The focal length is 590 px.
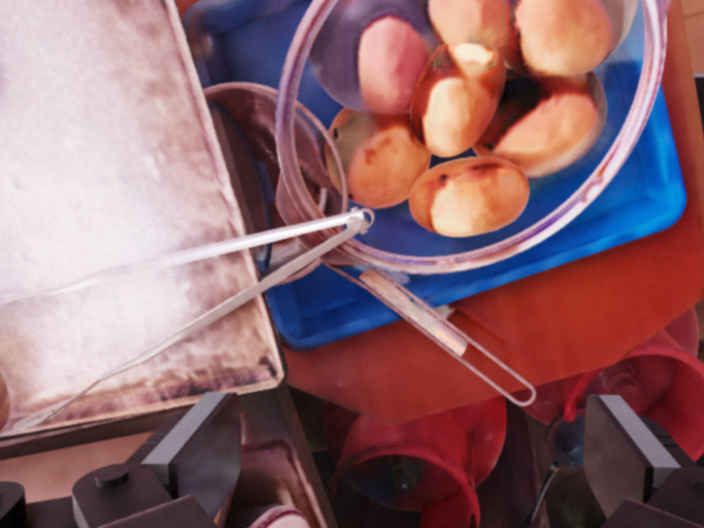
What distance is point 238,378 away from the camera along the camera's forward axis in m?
0.436

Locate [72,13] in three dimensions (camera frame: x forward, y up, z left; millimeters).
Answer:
(387, 157, 173)

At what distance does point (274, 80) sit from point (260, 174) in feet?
0.261

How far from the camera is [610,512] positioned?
12.1 cm

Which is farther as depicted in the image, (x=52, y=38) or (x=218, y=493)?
(x=52, y=38)

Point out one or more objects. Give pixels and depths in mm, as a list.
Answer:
- orange-tan rounded food [394, 162]: 437 mm
- utensil [428, 324]: 485 mm

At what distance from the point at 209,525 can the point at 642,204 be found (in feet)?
1.554

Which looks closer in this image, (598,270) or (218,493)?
(218,493)

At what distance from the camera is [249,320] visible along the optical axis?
1.397 feet

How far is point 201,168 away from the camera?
0.401 meters

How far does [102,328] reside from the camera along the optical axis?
0.447 m

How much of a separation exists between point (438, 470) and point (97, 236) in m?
0.600

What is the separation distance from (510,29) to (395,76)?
0.087m

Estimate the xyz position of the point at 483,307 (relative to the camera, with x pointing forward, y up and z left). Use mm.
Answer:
(523, -40, -120)

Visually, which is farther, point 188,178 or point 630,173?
point 630,173

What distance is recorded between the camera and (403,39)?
0.403 metres

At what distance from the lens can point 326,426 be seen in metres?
0.911

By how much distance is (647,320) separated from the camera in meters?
0.503
